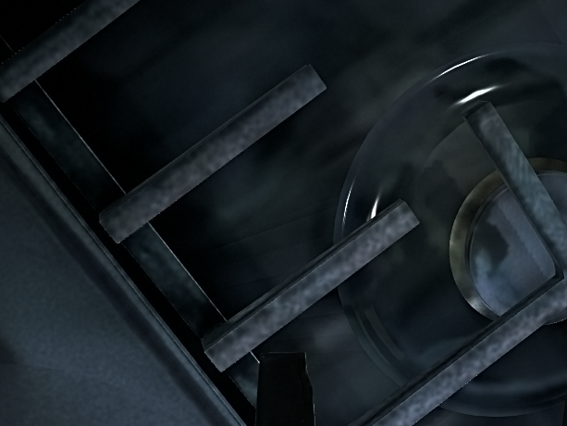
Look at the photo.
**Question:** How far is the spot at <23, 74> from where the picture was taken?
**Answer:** 33.4 cm.

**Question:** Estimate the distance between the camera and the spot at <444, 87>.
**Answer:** 41.1 cm.

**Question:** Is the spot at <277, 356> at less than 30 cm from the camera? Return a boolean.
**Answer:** True

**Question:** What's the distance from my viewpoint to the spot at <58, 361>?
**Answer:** 35.9 cm.

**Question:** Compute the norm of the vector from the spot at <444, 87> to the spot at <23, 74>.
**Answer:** 16.0 cm.

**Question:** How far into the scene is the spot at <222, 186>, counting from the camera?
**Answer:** 40.6 cm.

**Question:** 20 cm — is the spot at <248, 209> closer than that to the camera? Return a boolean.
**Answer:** False

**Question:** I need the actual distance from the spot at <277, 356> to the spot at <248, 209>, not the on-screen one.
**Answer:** 25.1 cm.

